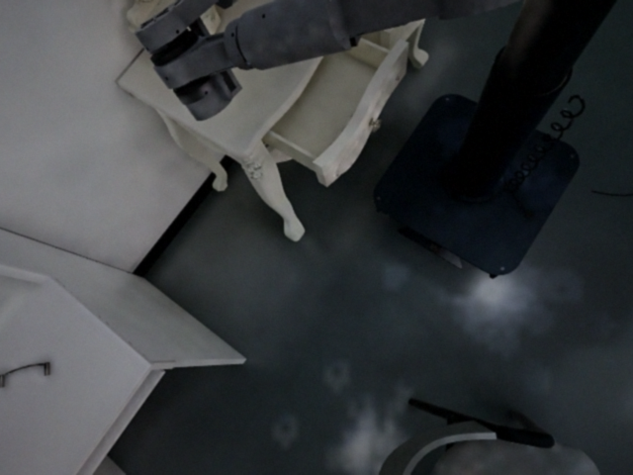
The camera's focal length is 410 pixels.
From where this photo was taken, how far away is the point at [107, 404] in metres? 0.9m from the camera.
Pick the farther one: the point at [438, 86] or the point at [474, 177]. I'd go with the point at [438, 86].
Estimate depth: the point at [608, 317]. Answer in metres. Estimated at 1.5m.
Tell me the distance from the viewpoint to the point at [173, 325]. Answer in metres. The camera is 1.3m from the point at [173, 325].
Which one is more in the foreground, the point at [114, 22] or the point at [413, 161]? Pretty sure it's the point at [114, 22].
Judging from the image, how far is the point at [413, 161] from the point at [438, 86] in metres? That's roughly 0.6m.
